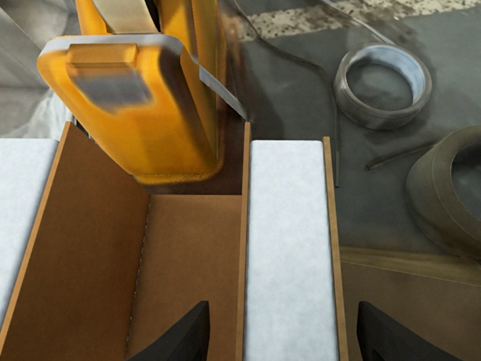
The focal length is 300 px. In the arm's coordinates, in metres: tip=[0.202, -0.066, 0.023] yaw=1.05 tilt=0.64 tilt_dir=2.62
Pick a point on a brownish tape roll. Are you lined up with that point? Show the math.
Brownish tape roll: pixel (454, 234)
Where the gripper would land, going straight down: (274, 301)
Offset right in the image ~ 0.135 m
Offset up in the image ~ 0.046 m
Image right, in the arm's axes = (cos(yaw), sin(yaw)) = (cos(1.05), sin(1.05)) = (0.498, 0.867)
Image up, in the arm's axes = (-sin(yaw), cos(yaw)) = (-0.867, 0.498)
Move = offset right * image right + offset up * image up = 0.135 * (0.498, 0.867) + 0.046 * (-0.867, 0.498) = (0.027, 0.140) m
Target = tip + move = (0.202, -0.066) + (0.027, 0.140) = (0.229, 0.074) m
Distance to move = sqrt(0.027**2 + 0.140**2) = 0.143 m
Lined up (within 0.02 m)? 0.143 >= 0.02, so no
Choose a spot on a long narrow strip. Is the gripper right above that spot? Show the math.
Long narrow strip: pixel (338, 177)
Where the gripper would land, going straight down: (274, 301)
Offset right in the image ~ 0.060 m
Offset up in the image ~ 0.102 m
Image right, in the arm's axes = (cos(yaw), sin(yaw)) = (cos(1.05), sin(1.05)) = (0.498, 0.867)
Image up, in the arm's axes = (-sin(yaw), cos(yaw)) = (-0.867, 0.498)
Move = offset right * image right + offset up * image up = 0.060 * (0.498, 0.867) + 0.102 * (-0.867, 0.498) = (-0.059, 0.103) m
Target = tip + move = (0.202, -0.066) + (-0.059, 0.103) = (0.143, 0.037) m
Distance to move = sqrt((-0.059)**2 + 0.103**2) = 0.119 m
Lined up (within 0.02 m)? 0.119 >= 0.02, so no
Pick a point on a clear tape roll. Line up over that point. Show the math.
Clear tape roll: pixel (399, 57)
Where the gripper would land, going straight down: (274, 301)
Offset right in the image ~ 0.132 m
Offset up in the image ~ 0.229 m
Image right, in the arm's axes = (cos(yaw), sin(yaw)) = (cos(1.05), sin(1.05)) = (0.498, 0.867)
Image up, in the arm's axes = (-sin(yaw), cos(yaw)) = (-0.867, 0.498)
Move = offset right * image right + offset up * image up = 0.132 * (0.498, 0.867) + 0.229 * (-0.867, 0.498) = (-0.133, 0.228) m
Target = tip + move = (0.202, -0.066) + (-0.133, 0.228) = (0.069, 0.162) m
Distance to move = sqrt((-0.133)**2 + 0.228**2) = 0.264 m
Lined up before the move (within 0.02 m)? 0.264 >= 0.02, so no
